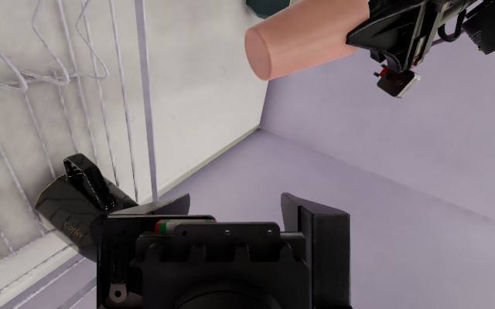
[INFO] the surface at (32,116) sideways correction (inches; positive means right): -8
[INFO] gripper approach distance the white wire dish rack at (54,77) (inches): 1
[INFO] in-plane offset from the gripper's centerline to the pink cup at (270,49) (inches; count right and down as positive): +1, -6
[INFO] range to the surface at (85,302) from gripper tips (inches): 12
[INFO] wrist-cam end effector alignment to the surface at (276,33) (inches; positive means right and down): +2, -7
[INFO] sideways and up-down TCP shift to the white wire dish rack at (54,77) (inches; count right and down as positive): -7, -5
[INFO] sensor-to-pink cup at (270,49) distance (inches): 9
